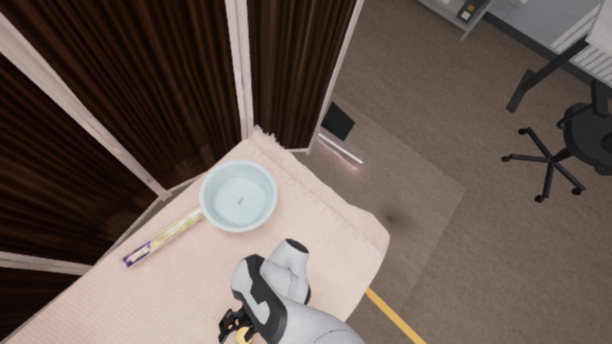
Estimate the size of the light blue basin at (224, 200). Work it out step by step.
True size ≈ 25.6 cm
Edges: (198, 195), (277, 195)
Apparent size = 277 - 198 = 79 px
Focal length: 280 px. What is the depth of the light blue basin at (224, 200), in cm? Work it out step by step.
Depth = focal length * true size / apparent size = 280 * 25.6 / 79 = 90.7 cm
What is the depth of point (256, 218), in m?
0.992
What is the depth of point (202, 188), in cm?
91.5
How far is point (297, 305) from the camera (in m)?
0.451
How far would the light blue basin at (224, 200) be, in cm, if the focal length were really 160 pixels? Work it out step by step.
Depth = focal length * true size / apparent size = 160 * 25.6 / 79 = 51.8 cm
